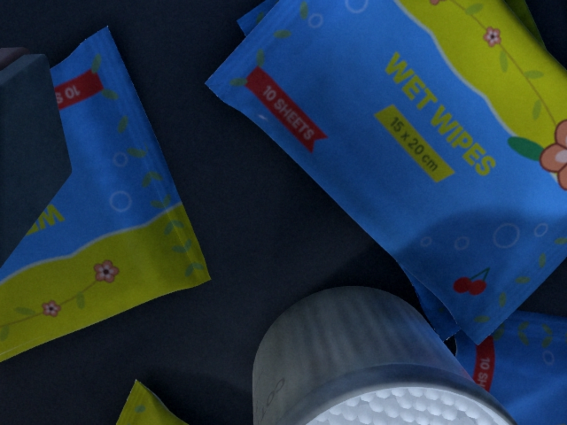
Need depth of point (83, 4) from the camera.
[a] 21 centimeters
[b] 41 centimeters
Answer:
a
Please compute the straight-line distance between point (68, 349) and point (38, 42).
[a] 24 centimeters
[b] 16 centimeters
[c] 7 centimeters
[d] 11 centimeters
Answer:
d
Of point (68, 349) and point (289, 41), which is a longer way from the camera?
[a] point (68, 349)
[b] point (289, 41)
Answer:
a
